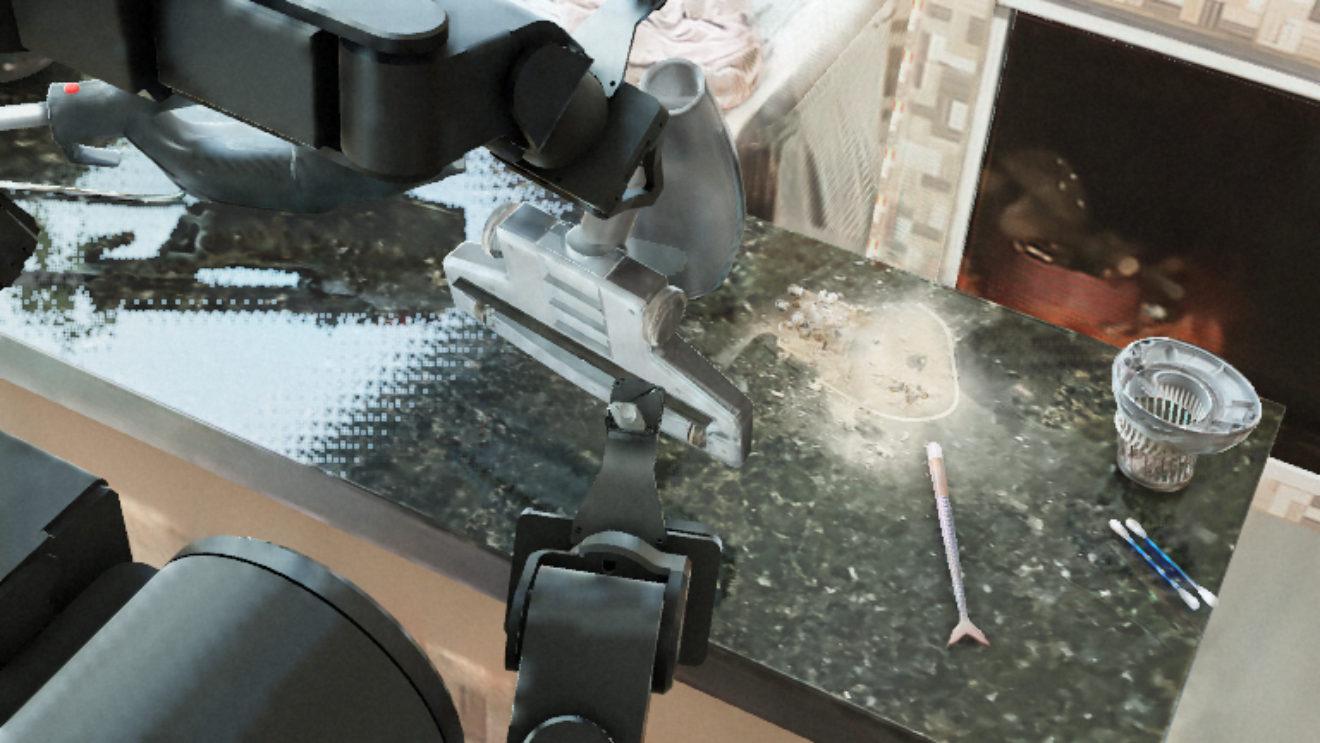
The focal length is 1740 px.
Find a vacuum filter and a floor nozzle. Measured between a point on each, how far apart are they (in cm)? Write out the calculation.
Vacuum filter: at (1229, 417), depth ~ 107.1 cm
Floor nozzle: at (552, 307), depth ~ 105.1 cm
Offset across the image ~ 42.0 cm
Depth offset = 107.1 - 105.1 = 2.0 cm
Straight-line distance = sqrt(offset across the image**2 + depth offset**2) = sqrt(42.0**2 + 2.0**2) = 42.0 cm
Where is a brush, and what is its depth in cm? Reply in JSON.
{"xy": [966, 625], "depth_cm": 101.3}
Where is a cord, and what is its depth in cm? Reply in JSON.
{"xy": [103, 193], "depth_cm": 125.5}
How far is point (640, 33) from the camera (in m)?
1.682
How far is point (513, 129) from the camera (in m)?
0.851
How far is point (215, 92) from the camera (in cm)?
84.2
